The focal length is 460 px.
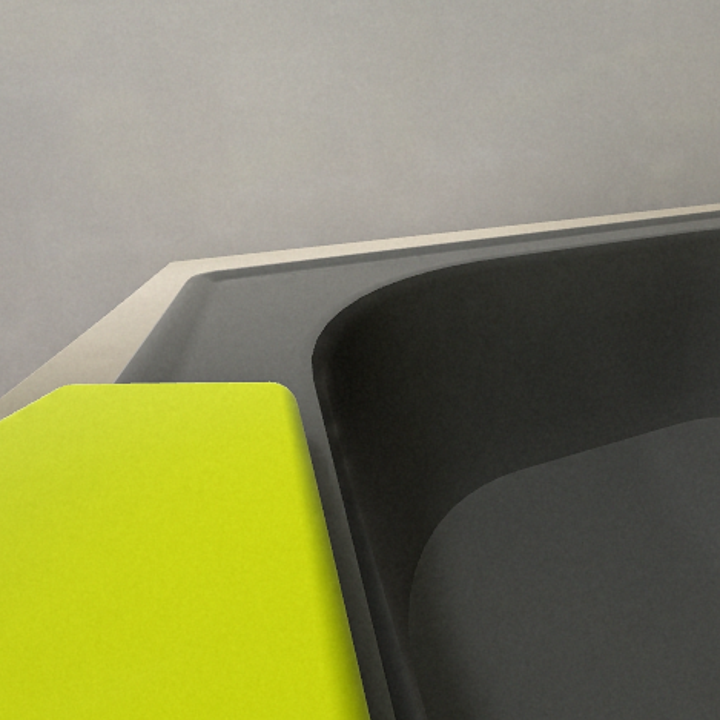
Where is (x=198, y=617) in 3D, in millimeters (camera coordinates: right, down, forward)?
(-13, 22, 43)

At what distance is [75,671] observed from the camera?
4.1cm

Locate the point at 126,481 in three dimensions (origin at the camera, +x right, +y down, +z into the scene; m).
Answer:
(-0.029, 0.015, 0.065)

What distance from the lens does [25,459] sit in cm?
7.5

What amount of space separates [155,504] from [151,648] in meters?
0.020

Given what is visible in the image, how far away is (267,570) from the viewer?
0.152 feet

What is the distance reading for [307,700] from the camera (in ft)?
0.113

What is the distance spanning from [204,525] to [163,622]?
0.012 m

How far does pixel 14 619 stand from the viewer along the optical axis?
0.047m

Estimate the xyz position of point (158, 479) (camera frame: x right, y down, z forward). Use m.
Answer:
(-0.024, 0.015, 0.064)

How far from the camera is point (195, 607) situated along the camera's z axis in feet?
0.145

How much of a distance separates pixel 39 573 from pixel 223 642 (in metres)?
0.024

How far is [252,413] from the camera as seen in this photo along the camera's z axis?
78 mm

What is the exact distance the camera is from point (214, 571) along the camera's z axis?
4.8 centimetres

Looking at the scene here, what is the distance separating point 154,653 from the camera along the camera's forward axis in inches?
1.60

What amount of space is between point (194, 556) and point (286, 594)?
0.040 ft

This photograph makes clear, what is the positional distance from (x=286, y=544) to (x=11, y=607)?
0.025 m
